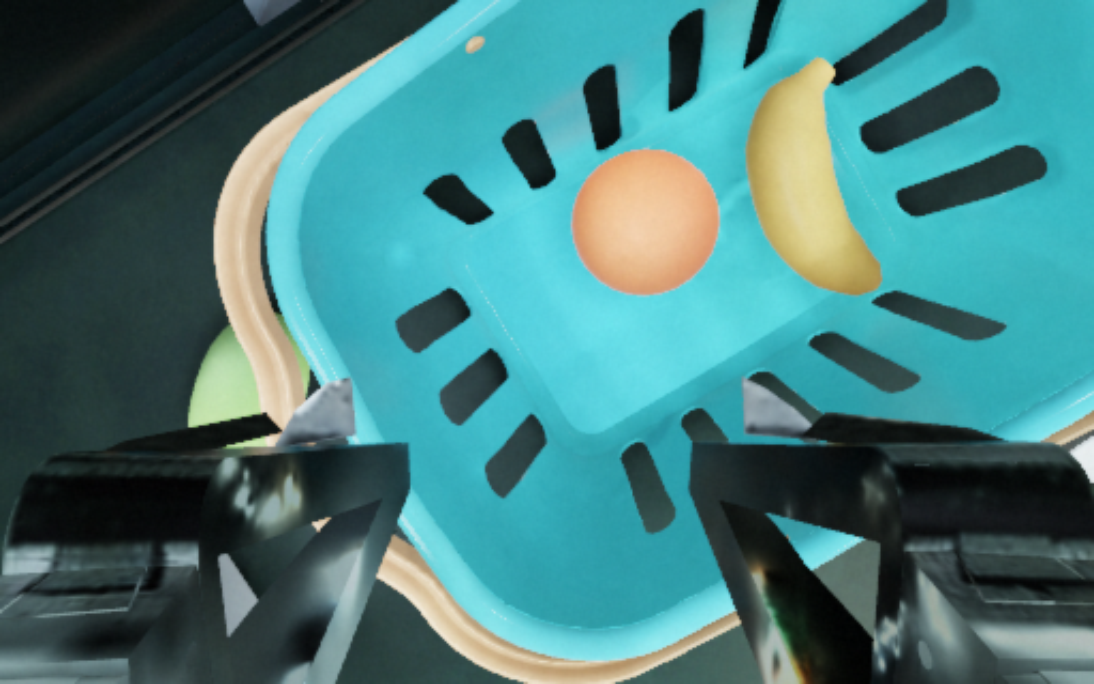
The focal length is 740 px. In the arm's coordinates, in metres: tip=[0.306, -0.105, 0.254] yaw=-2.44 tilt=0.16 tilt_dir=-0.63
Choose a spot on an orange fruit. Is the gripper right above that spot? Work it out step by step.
Orange fruit: pixel (652, 206)
Going straight down, the gripper lands at: (566, 360)
Offset right in the picture ~ 0.032 m
Offset up in the picture ~ 0.064 m
Picture right, in the arm's axes = (cos(yaw), sin(yaw)) = (cos(-2.44), sin(-2.44)) = (-0.764, -0.645)
Picture up, in the arm's axes = (-sin(yaw), cos(yaw)) = (0.645, -0.764)
Move = offset right * picture right + offset up * picture up = 0.032 * (-0.764, -0.645) + 0.064 * (0.645, -0.764) = (0.017, -0.070) m
Goal = tip + move = (0.306, -0.105) + (0.017, -0.070) = (0.323, -0.175) m
Distance to move = sqrt(0.017**2 + (-0.070)**2) = 0.072 m
Lined up (within 0.02 m)? 0.072 >= 0.02, so no
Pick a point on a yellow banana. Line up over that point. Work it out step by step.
Yellow banana: pixel (808, 182)
Going straight down, the gripper lands at: (566, 360)
Offset right in the picture ~ 0.094 m
Offset up in the picture ~ 0.075 m
Picture right, in the arm's axes = (cos(yaw), sin(yaw)) = (cos(-2.44), sin(-2.44)) = (-0.764, -0.645)
Picture up, in the arm's axes = (-sin(yaw), cos(yaw)) = (0.645, -0.764)
Move = offset right * picture right + offset up * picture up = 0.094 * (-0.764, -0.645) + 0.075 * (0.645, -0.764) = (-0.023, -0.118) m
Goal = tip + move = (0.306, -0.105) + (-0.023, -0.118) = (0.283, -0.223) m
Distance to move = sqrt((-0.023)**2 + (-0.118)**2) = 0.120 m
Already lined up (within 0.02 m)? 0.120 >= 0.02, so no
